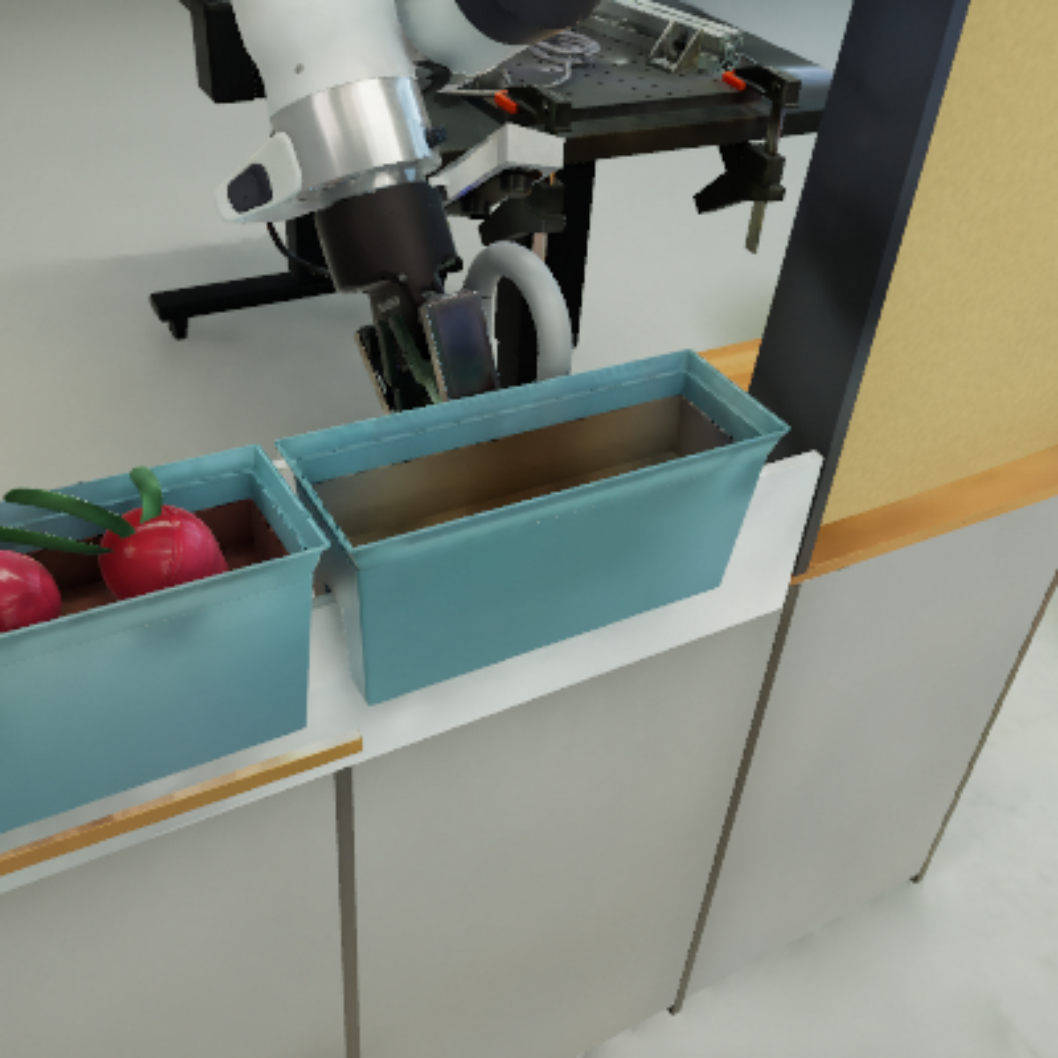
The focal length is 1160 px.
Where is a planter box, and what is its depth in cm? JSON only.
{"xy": [628, 480], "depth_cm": 59.4}
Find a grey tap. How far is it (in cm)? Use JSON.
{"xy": [514, 255], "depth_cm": 66.9}
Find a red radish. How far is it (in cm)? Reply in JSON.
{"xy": [19, 585], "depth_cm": 48.9}
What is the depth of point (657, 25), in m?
1.255
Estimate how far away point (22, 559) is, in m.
0.501
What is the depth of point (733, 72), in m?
1.210
